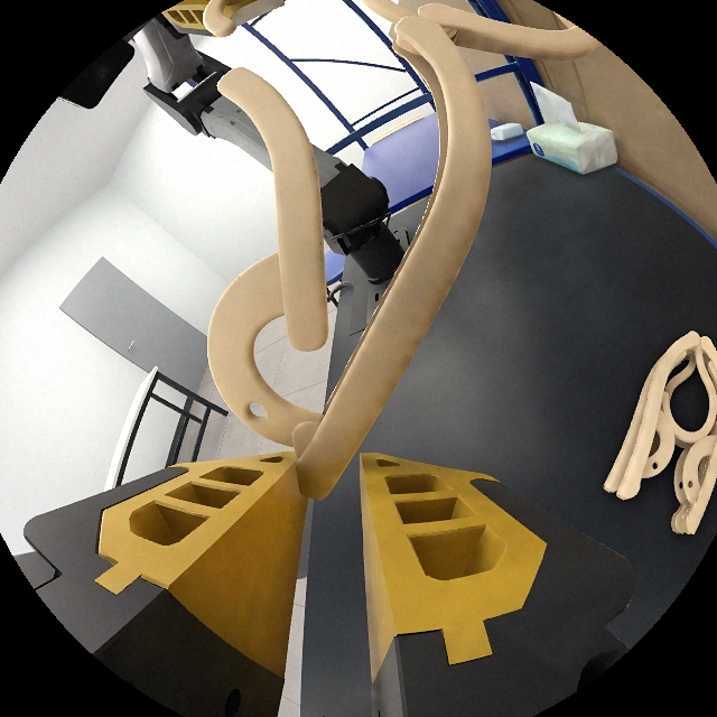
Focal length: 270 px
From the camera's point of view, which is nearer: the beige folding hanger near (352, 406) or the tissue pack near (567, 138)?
the beige folding hanger
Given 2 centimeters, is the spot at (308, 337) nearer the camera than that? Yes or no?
no
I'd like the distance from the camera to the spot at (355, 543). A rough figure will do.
19 centimeters
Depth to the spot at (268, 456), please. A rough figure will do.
6 centimeters
